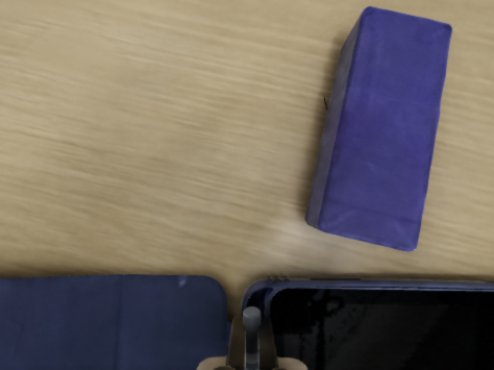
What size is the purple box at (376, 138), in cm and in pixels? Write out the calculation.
True span ≈ 12.2 cm
Opposite edges: (360, 240), (397, 11)
Span in pixels = √((397 - 360)² + (240 - 11)²) = 232 px
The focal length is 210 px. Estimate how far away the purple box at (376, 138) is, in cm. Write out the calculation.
Depth = focal length · true span / span in pixels = 210 · 12.2 / 232 = 11.0 cm
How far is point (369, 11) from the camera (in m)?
0.111
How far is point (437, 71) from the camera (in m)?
0.108
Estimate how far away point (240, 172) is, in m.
0.134
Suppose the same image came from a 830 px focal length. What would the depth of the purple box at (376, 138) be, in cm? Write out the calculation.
Depth = focal length · true span / span in pixels = 830 · 12.2 / 232 = 43.6 cm
